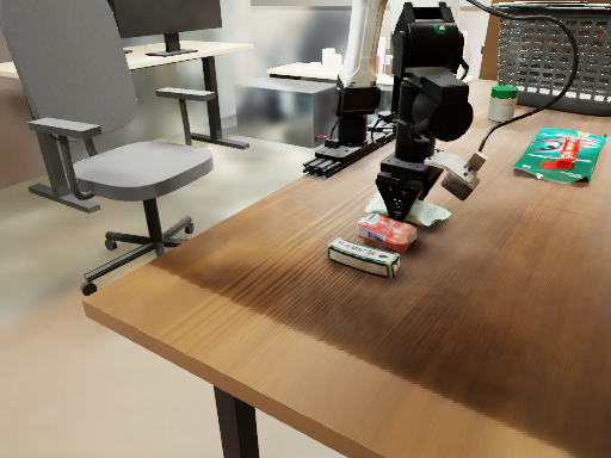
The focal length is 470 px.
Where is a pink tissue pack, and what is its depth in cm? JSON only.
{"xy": [396, 239], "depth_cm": 64.1}
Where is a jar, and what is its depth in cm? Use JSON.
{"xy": [499, 109], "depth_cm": 123.5}
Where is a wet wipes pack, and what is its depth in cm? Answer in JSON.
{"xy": [420, 208], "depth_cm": 71.3}
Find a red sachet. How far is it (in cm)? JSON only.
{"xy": [568, 153], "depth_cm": 94.4}
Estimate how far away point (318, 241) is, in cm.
68.4
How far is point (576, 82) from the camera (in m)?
1.27
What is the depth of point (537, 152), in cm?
99.2
